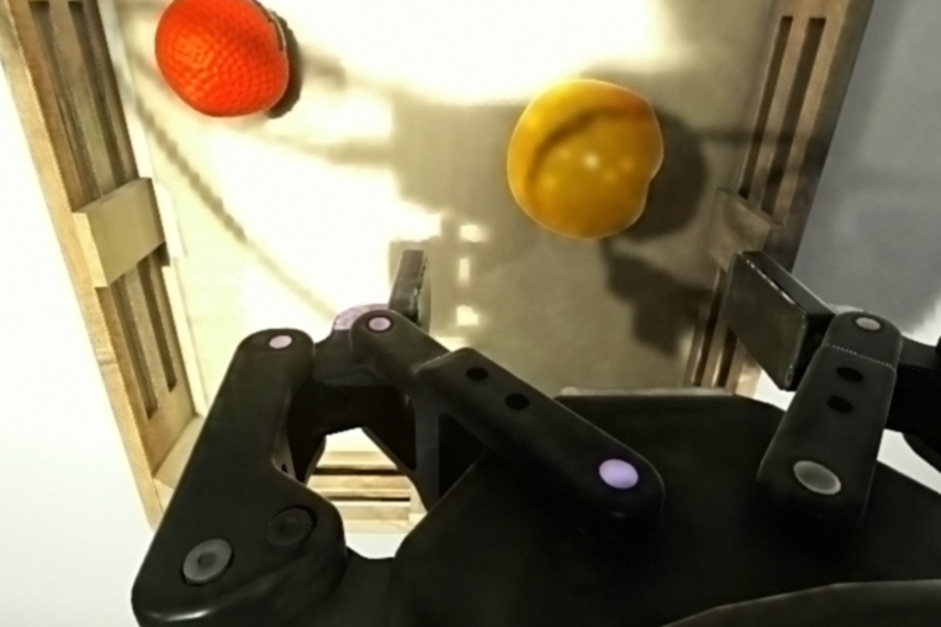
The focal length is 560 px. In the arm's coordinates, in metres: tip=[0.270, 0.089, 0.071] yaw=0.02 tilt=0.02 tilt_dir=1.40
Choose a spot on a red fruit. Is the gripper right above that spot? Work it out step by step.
Red fruit: at (248, 66)
Going straight down, the gripper lands at: (550, 215)
Gap right in the image: about -0.108 m
Gap up in the image: about 0.050 m
Image right, in the arm's axes = (cos(yaw), sin(yaw)) = (cos(0.02), sin(0.02)) = (1.000, 0.020)
Image up, in the arm's axes = (-sin(yaw), cos(yaw)) = (-0.020, 1.000)
Move = gap right * image right + gap up * image up = -0.108 * (1.000, 0.020) + 0.050 * (-0.020, 1.000) = (-0.109, 0.048) m
New position = tip + move = (0.270, 0.089) + (-0.109, 0.048) = (0.161, 0.137) m
Length of the move = sqrt((-0.109)^2 + 0.048^2) = 0.119 m
Lined up (within 0.02 m)? 0.119 >= 0.02, so no
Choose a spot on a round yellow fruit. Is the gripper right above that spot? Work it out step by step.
Round yellow fruit: at (572, 140)
Going straight down, the gripper lands at: (550, 215)
Gap right in the image: about 0.005 m
Gap up in the image: about 0.029 m
Image right, in the arm's axes = (cos(yaw), sin(yaw)) = (cos(0.02), sin(0.02)) = (1.000, 0.020)
Image up, in the arm's axes = (-sin(yaw), cos(yaw)) = (-0.020, 1.000)
Move = gap right * image right + gap up * image up = 0.005 * (1.000, 0.020) + 0.029 * (-0.020, 1.000) = (0.004, 0.029) m
New position = tip + move = (0.270, 0.089) + (0.004, 0.029) = (0.274, 0.118) m
Length of the move = sqrt(0.004^2 + 0.029^2) = 0.029 m
Lined up (within 0.02 m)? 0.029 >= 0.02, so no
